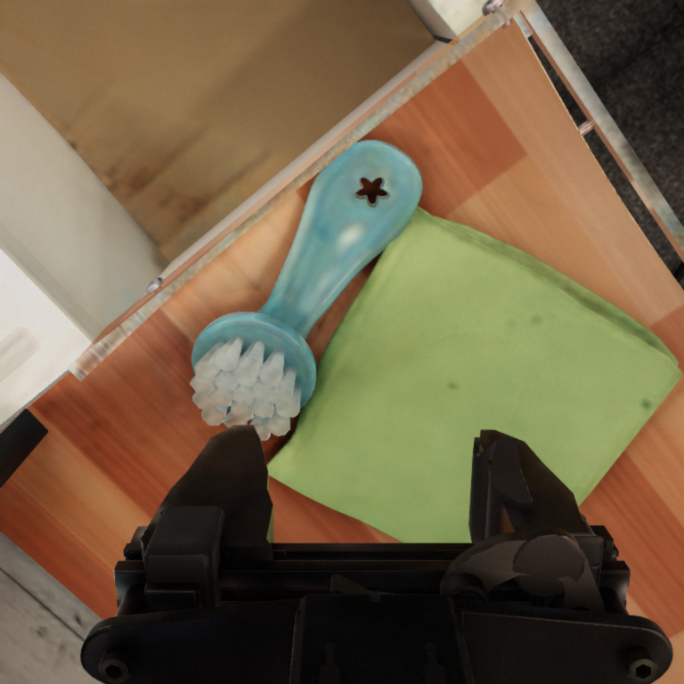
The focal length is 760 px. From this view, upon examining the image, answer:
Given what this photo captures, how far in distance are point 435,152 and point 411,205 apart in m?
0.018

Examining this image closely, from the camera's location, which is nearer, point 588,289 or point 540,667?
point 540,667

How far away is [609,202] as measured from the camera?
224 mm

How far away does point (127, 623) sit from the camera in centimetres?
12.7

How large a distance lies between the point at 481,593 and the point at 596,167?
139 mm

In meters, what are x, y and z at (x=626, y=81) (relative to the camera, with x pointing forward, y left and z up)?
(0.702, -0.262, 0.240)

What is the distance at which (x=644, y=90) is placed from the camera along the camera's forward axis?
70.4 centimetres

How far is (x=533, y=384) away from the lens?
24.3cm

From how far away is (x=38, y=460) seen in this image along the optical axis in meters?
0.268

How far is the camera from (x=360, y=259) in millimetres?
229

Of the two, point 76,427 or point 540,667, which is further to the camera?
point 76,427

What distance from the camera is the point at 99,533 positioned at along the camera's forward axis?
10.99 inches

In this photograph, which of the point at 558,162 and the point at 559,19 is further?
the point at 559,19

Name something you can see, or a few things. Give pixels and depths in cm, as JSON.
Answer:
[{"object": "light blue brush", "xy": [266, 357], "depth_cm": 23.4}]

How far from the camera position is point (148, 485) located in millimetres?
270

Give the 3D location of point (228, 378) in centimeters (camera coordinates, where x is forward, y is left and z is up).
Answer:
(22.4, 3.3, -1.1)

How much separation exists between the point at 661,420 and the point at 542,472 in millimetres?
106

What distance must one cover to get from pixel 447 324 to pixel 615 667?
0.124 metres
